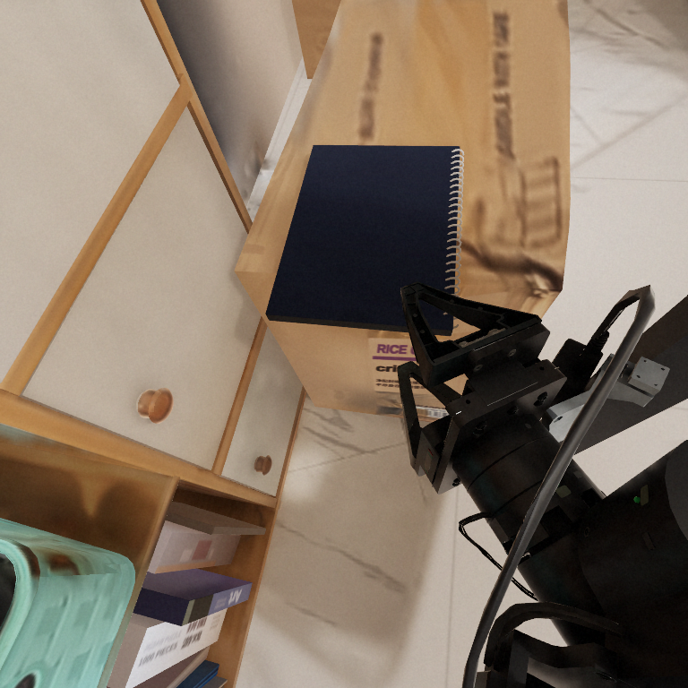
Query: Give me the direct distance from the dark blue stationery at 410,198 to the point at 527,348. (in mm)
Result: roughly 222 mm
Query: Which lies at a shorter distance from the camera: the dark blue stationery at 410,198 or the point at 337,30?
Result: the dark blue stationery at 410,198
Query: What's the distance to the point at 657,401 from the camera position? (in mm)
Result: roughly 326 mm
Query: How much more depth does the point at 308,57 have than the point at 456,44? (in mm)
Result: roughly 668 mm
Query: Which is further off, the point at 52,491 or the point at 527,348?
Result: the point at 52,491
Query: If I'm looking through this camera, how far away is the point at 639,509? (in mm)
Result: roughly 125 mm
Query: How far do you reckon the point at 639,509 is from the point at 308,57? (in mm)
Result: roughly 1403 mm
